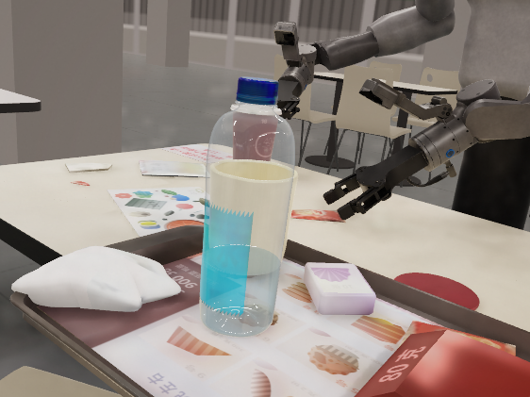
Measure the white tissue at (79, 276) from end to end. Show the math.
True size ≈ 12.6 cm
Opposite edges: (27, 273), (177, 283)
Apparent size = √((177 − 27)² + (283 − 273)²) = 150 px
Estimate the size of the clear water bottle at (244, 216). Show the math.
True size ≈ 18.3 cm
Opposite edges: (233, 336), (256, 104)
Apparent size = √((256 − 233)² + (336 − 104)²) = 233 px
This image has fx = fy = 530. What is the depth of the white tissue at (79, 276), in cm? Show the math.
Distance = focal length × true size ÷ apparent size = 530 × 12.6 ÷ 150 = 44.5 cm
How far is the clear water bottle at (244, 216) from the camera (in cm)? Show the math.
Distance = focal length × true size ÷ apparent size = 530 × 18.3 ÷ 233 = 41.6 cm
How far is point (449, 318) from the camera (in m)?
0.50
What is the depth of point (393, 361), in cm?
39.0
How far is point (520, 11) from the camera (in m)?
0.83
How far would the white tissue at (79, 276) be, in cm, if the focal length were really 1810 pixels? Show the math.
Distance = focal length × true size ÷ apparent size = 1810 × 12.6 ÷ 150 = 152.0 cm
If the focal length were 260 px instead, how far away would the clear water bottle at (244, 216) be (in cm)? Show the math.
Distance = focal length × true size ÷ apparent size = 260 × 18.3 ÷ 233 = 20.4 cm
